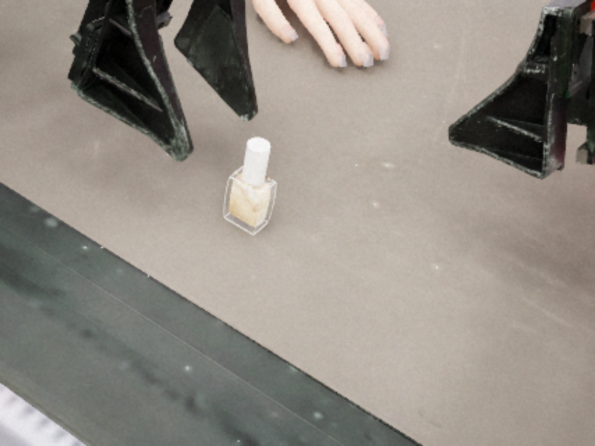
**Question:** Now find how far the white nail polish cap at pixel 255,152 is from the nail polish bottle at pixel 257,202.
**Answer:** 1.4 inches.

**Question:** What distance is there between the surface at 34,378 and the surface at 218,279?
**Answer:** 5.2 inches.

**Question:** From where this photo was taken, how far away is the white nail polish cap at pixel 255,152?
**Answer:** 20.7 inches.

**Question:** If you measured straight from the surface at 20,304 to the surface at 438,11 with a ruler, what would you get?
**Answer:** 21.2 inches.

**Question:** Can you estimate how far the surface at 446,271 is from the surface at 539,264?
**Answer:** 2.9 inches.

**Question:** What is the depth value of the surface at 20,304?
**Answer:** 19.0 inches.

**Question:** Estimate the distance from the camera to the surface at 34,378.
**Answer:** 17.6 inches.

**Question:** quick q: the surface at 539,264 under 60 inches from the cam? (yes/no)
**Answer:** Yes.

